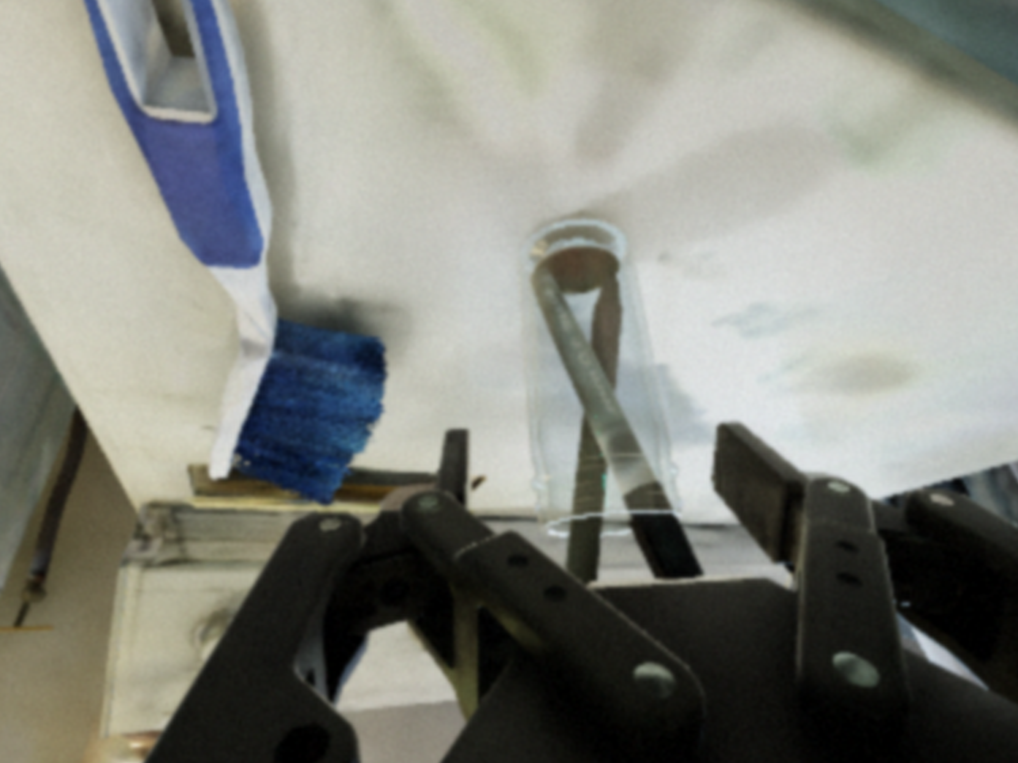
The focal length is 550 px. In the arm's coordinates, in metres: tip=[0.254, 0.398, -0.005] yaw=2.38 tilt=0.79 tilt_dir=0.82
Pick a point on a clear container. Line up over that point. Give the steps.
Clear container: pixel (579, 264)
Going straight down, the gripper lands at: (582, 397)
Offset right in the image: about 0.001 m
Offset up in the image: about 0.016 m
Image right, in the arm's axes = (cos(yaw), sin(yaw)) = (cos(2.38), sin(2.38)) = (-0.724, 0.690)
Image up, in the arm's axes = (-sin(yaw), cos(yaw)) = (-0.690, -0.724)
Move = offset right * image right + offset up * image up = 0.001 * (-0.724, 0.690) + 0.016 * (-0.690, -0.724) = (-0.012, -0.011) m
Goal = tip + move = (0.254, 0.398) + (-0.012, -0.011) = (0.242, 0.387) m
Length of the move = sqrt((-0.012)^2 + (-0.011)^2) = 0.016 m
Lined up before moving (within 0.02 m)? 0.016 < 0.02, so yes
